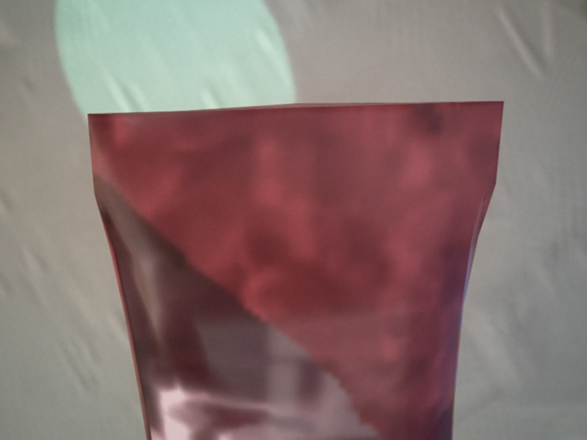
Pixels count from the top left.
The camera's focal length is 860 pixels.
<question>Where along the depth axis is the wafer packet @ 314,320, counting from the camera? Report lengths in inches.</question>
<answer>3.3in</answer>
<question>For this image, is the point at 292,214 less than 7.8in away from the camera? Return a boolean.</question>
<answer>true</answer>
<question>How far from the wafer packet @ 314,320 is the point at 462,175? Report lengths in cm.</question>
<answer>2.0cm</answer>
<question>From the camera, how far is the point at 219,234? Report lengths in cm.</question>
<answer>8.0cm</answer>
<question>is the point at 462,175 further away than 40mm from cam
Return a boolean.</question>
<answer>true</answer>
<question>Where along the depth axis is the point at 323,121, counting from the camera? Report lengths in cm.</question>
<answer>7.9cm</answer>
